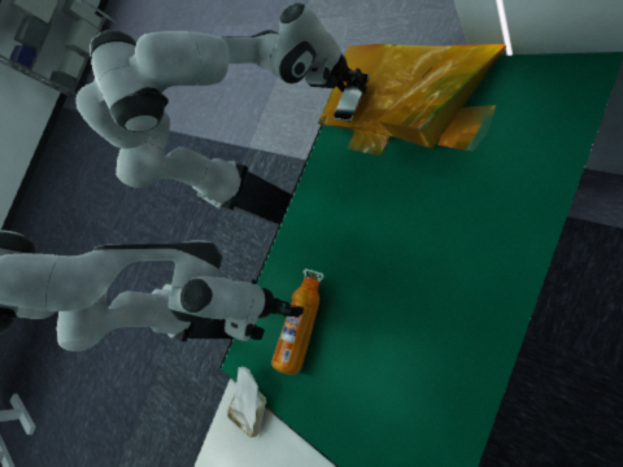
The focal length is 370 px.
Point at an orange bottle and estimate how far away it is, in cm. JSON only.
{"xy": [297, 332], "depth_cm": 103.8}
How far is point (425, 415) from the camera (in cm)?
87.3
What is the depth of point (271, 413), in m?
1.097
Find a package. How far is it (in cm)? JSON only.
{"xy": [413, 88], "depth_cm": 103.3}
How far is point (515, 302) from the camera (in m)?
0.831
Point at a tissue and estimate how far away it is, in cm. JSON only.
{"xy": [243, 402], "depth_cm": 110.3}
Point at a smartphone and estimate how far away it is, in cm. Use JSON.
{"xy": [353, 97], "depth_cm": 116.6}
